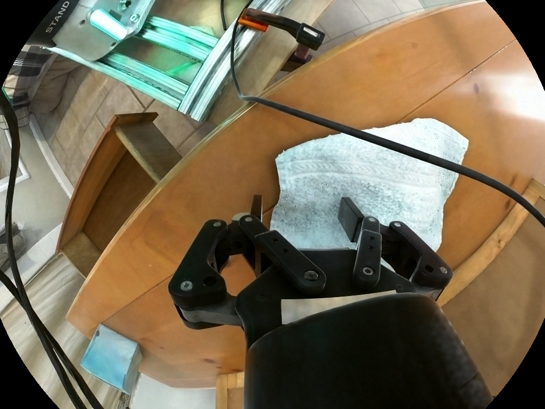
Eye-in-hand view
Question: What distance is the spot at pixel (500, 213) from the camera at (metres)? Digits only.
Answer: 0.204

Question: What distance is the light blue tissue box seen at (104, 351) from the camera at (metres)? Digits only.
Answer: 0.253

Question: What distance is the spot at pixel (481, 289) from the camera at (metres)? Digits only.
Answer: 0.185

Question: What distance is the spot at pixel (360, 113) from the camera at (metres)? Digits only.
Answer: 0.152

